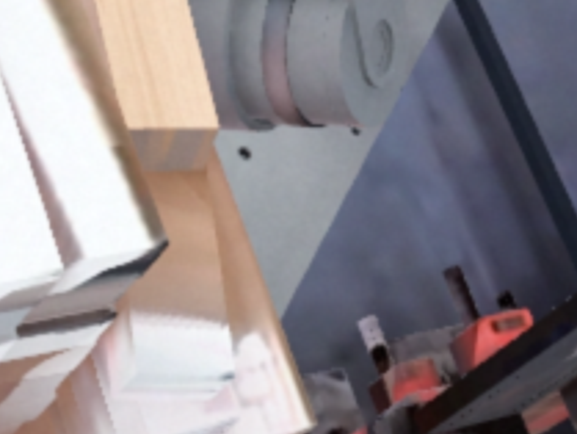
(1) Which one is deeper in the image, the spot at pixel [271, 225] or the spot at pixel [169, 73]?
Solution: the spot at pixel [271, 225]
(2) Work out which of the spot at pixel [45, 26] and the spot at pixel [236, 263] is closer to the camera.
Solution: the spot at pixel [45, 26]
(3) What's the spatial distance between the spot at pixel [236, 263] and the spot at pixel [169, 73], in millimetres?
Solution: 101 mm
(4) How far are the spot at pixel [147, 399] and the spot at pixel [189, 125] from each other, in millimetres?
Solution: 110 mm
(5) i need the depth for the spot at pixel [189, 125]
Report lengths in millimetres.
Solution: 695 mm
